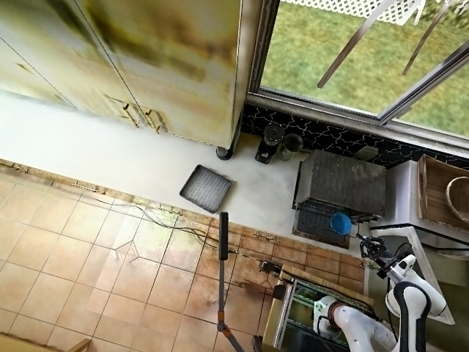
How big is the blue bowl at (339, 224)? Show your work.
Real size ≈ 11.1 cm
Edge pixels: (336, 232), (345, 215)
Size in the image = √((345 − 336)² + (232 − 215)²) = 19 px
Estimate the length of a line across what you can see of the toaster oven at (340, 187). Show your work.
Real size ≈ 52.8 cm
Edge pixels: (327, 244), (348, 157)
Size in the image = √((348 − 327)² + (244 − 157)²) = 89 px
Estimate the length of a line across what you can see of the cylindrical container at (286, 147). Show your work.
Real size ≈ 19.4 cm
Edge pixels: (278, 156), (298, 136)
Size in the image = √((298 − 278)² + (156 − 136)²) = 28 px
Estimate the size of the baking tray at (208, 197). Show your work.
Real size ≈ 26.5 cm
Edge pixels: (188, 178), (223, 198)
Size in the image = √((223 − 188)² + (198 − 178)²) = 40 px
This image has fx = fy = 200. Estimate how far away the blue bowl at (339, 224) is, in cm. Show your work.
Depth = focal length × real size / size in the image = 200 × 11.1 / 19 = 116.8 cm
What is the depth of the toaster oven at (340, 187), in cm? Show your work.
Depth = focal length × real size / size in the image = 200 × 52.8 / 89 = 118.7 cm
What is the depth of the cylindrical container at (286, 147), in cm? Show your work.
Depth = focal length × real size / size in the image = 200 × 19.4 / 28 = 138.6 cm
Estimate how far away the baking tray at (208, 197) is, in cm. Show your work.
Depth = focal length × real size / size in the image = 200 × 26.5 / 40 = 132.5 cm
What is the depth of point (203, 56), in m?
0.504
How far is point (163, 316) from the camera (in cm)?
187.6
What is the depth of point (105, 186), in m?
1.300
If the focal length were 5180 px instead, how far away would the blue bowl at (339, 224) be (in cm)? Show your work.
Depth = focal length × real size / size in the image = 5180 × 11.1 / 19 = 3026.2 cm
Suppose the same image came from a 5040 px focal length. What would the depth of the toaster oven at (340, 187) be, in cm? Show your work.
Depth = focal length × real size / size in the image = 5040 × 52.8 / 89 = 2990.0 cm
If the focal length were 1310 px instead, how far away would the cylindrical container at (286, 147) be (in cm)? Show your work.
Depth = focal length × real size / size in the image = 1310 × 19.4 / 28 = 907.6 cm
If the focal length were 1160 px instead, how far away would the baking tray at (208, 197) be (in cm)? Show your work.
Depth = focal length × real size / size in the image = 1160 × 26.5 / 40 = 768.5 cm
